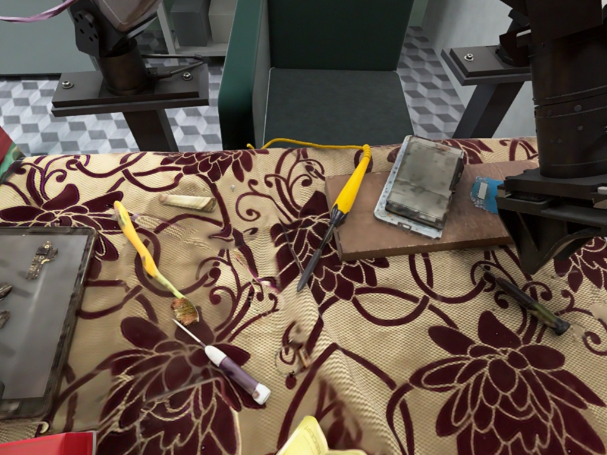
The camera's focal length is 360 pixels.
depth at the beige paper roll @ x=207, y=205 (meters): 0.445
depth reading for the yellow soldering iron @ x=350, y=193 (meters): 0.427
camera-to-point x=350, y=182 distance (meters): 0.440
